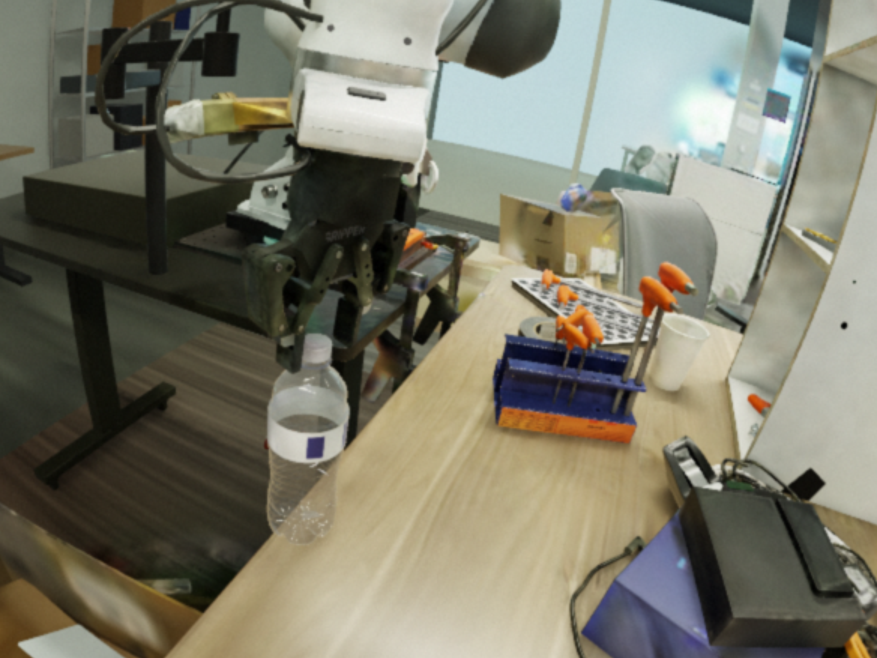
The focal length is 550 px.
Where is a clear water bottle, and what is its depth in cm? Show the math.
Location: (298, 495)
Edge pixels: (269, 450), (343, 450)
Span in the image = 343 - 269 = 74 px
Physical span ≈ 6.3 cm
Depth = focal length × physical span / span in the image = 550 × 6.3 / 74 = 46.8 cm
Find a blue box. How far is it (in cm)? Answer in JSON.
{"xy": [667, 648], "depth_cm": 36.1}
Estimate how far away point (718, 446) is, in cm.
72.0
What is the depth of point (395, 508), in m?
0.551
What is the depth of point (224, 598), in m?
0.420
